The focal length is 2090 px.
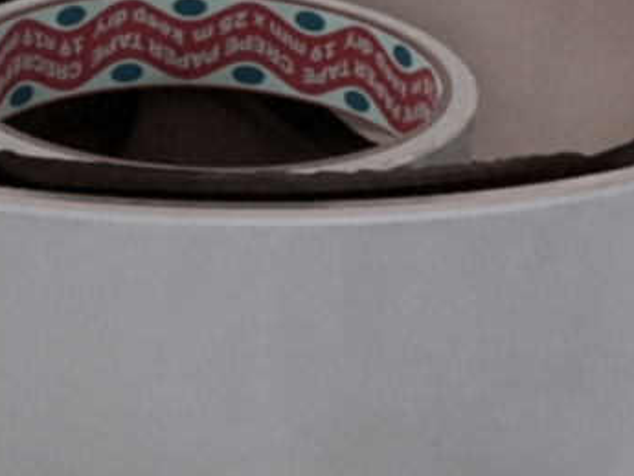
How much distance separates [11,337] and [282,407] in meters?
0.031

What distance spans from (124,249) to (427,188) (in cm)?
3.5

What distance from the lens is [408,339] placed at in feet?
0.772

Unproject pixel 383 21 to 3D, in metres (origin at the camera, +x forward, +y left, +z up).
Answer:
(0.373, -0.012, 0.039)

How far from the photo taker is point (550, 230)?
0.235m

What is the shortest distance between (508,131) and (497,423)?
154 mm

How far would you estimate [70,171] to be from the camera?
0.222 m

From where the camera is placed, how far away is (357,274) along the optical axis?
22.8 centimetres

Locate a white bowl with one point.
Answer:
(339, 416)

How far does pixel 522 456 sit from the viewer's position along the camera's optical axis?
0.255m

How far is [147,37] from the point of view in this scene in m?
0.384

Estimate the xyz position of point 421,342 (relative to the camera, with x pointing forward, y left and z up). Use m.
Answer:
(0.236, -0.012, -0.012)

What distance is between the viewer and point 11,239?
8.81 inches

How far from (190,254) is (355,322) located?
2.1 centimetres

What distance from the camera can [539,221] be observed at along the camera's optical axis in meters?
0.233
